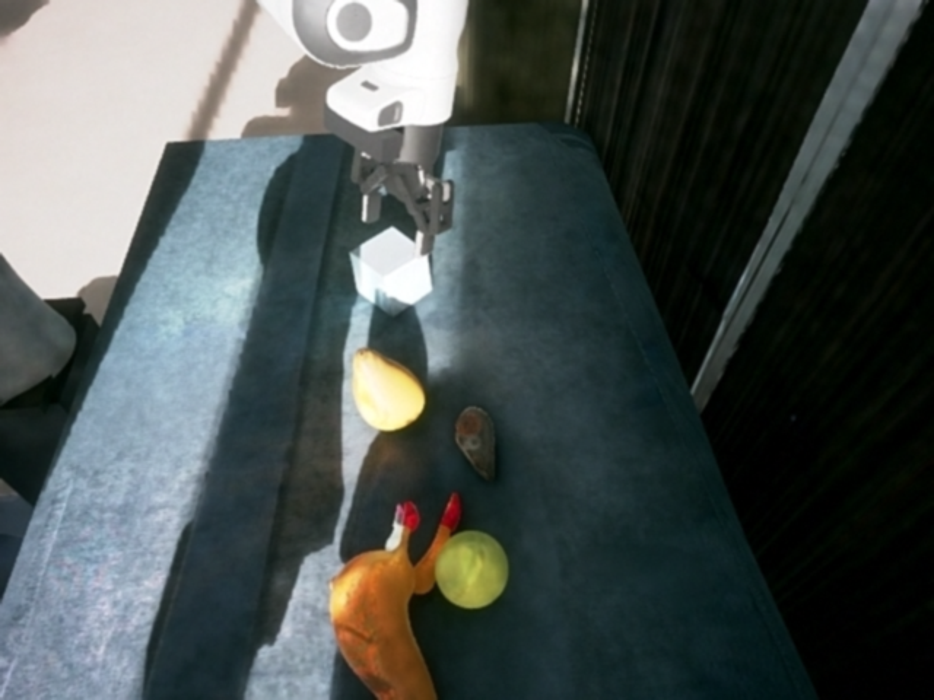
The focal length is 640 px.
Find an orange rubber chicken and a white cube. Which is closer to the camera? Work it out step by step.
Orange rubber chicken: at (361, 632), depth ≈ 51.0 cm
White cube: at (386, 274), depth ≈ 76.5 cm
Compare the depths: 51.0 < 76.5
Closer to the camera: orange rubber chicken
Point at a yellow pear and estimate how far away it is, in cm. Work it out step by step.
Location: (397, 393)
Endpoints: (353, 377), (420, 412)
Span in pixels = √((420 - 353)² + (412 - 377)²) = 76 px
Physical span ≈ 8.4 cm
Distance from the camera = focal length × physical span / span in pixels = 640 × 8.4 / 76 = 70.7 cm
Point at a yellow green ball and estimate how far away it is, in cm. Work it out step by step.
Location: (461, 575)
Endpoints: (434, 569), (507, 569)
Span in pixels = 507 - 434 = 73 px
Physical span ≈ 6.4 cm
Distance from the camera = focal length × physical span / span in pixels = 640 × 6.4 / 73 = 56.1 cm
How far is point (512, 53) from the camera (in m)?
1.153
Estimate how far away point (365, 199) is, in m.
0.770
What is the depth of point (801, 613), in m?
0.755
